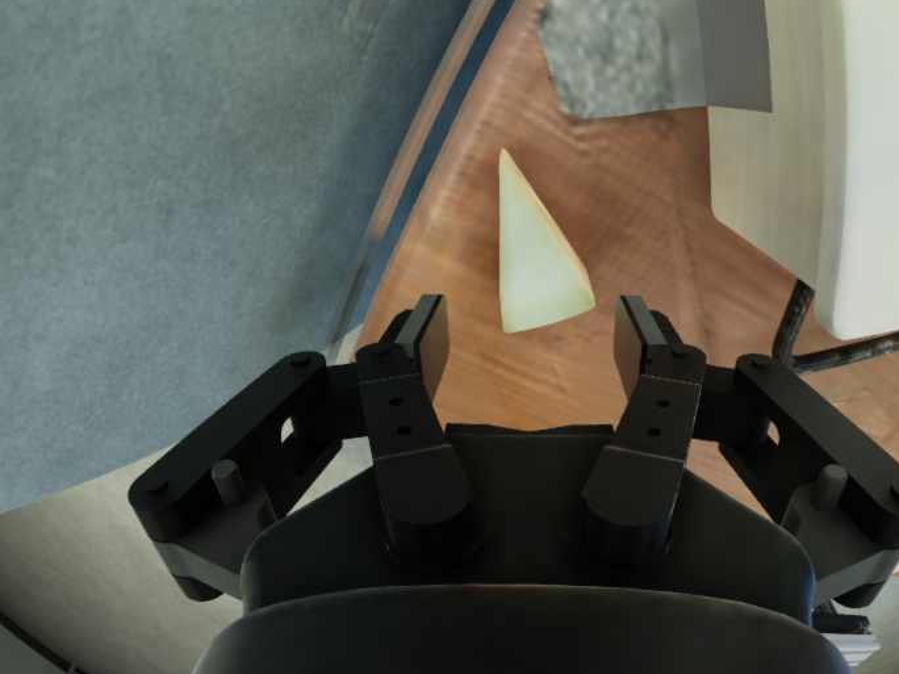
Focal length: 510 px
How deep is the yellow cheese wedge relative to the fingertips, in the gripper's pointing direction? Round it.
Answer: 2cm
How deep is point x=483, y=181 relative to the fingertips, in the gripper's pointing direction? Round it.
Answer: 5cm
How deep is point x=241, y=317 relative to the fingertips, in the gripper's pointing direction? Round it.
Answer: 7cm
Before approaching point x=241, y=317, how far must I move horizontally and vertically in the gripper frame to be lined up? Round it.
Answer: left: 15cm, down: 3cm
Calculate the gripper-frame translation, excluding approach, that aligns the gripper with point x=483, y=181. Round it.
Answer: left: 2cm, up: 4cm
